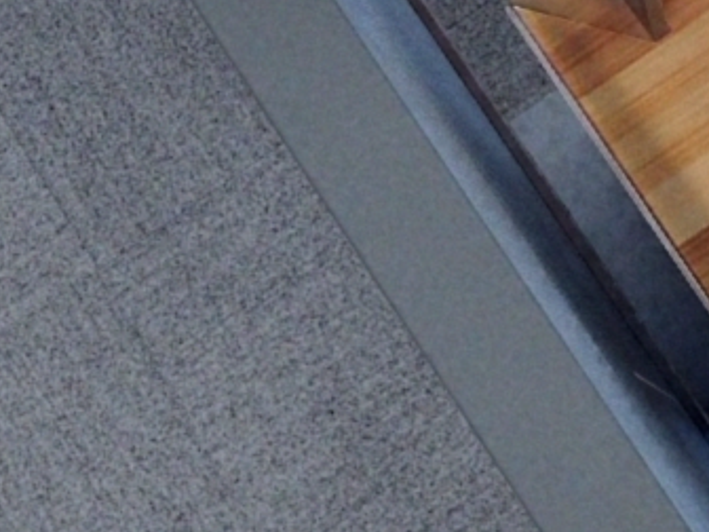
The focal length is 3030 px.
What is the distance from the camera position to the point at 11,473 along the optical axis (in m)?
2.193

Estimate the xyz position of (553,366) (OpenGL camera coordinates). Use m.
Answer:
(0.088, -0.044, -1.342)

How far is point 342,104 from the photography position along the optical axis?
1372 mm

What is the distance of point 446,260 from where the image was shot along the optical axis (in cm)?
135.6

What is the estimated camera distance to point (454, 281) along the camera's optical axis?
135.4 cm

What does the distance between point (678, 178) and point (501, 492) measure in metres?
0.607

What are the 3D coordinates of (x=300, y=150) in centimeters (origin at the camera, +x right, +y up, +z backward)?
(-2.4, 5.2, -137.3)

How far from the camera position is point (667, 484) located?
1425 millimetres

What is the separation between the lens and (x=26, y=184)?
221.2 centimetres

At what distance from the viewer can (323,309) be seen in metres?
2.160

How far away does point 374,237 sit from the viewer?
4.472 ft

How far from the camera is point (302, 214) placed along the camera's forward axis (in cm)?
217.0

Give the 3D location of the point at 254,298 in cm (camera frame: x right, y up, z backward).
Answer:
(-7.2, -2.3, -217.1)

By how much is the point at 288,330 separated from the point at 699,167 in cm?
65.8
